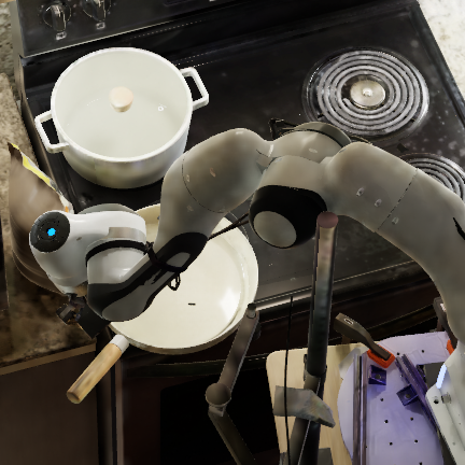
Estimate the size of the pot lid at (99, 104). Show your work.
Real size ≈ 24.7 cm
Endpoints: (50, 104), (191, 104)
Size in pixels = 191 − 50 = 141 px
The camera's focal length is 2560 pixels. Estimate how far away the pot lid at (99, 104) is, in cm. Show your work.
Distance from the camera = focal length × real size ÷ size in pixels = 2560 × 24.7 ÷ 141 = 448.5 cm
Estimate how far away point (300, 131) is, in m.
3.78
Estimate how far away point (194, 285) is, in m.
4.42
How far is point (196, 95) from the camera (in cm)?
466.2
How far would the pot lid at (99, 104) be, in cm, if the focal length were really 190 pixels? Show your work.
Distance from the camera = focal length × real size ÷ size in pixels = 190 × 24.7 ÷ 141 = 33.3 cm
